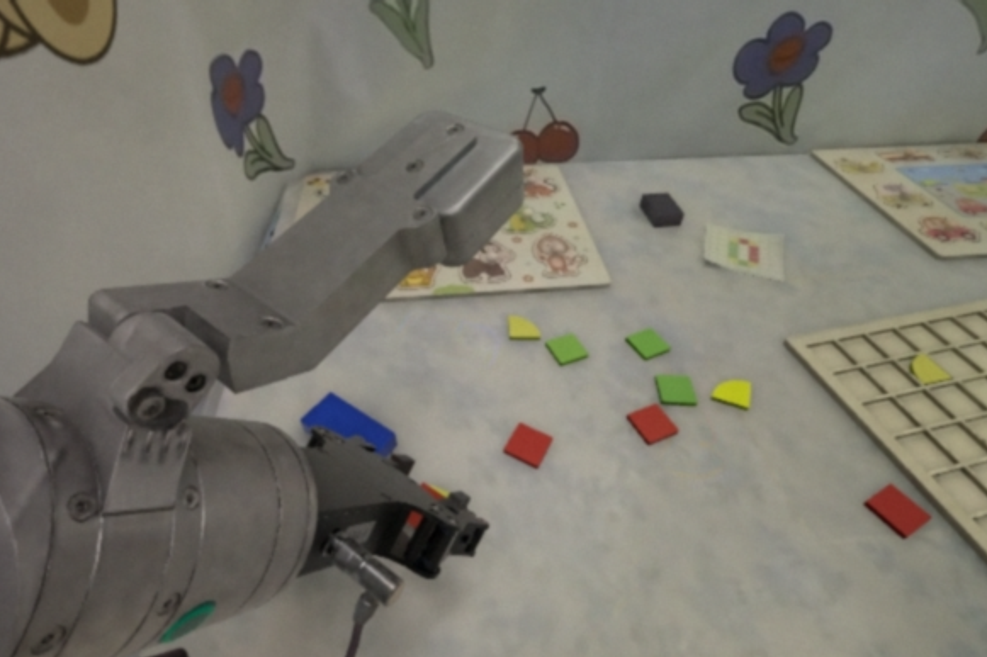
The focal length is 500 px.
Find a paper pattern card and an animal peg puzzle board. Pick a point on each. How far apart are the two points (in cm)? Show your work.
Paper pattern card: at (727, 253), depth ≈ 49.1 cm
Animal peg puzzle board: at (568, 214), depth ≈ 53.0 cm
Gap in the image plane ≈ 15.7 cm
Depth gap = 53.0 - 49.1 = 3.9 cm
Distance = √(gap in the image plane² + depth gap²) = √(15.7² + 3.9²) = 16.2 cm
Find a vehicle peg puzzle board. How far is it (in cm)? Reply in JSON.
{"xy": [943, 179], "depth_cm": 58.2}
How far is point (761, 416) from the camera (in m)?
0.359
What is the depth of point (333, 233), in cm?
13.6
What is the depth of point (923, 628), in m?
0.265
